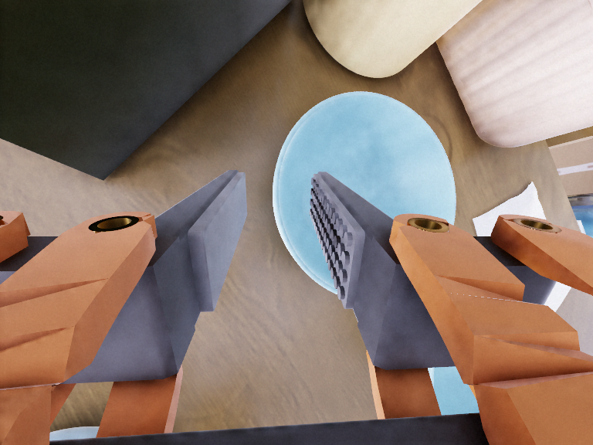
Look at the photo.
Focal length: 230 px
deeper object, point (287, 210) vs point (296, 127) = point (287, 210)
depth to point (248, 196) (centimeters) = 20.4
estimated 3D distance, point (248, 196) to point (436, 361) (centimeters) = 18.1
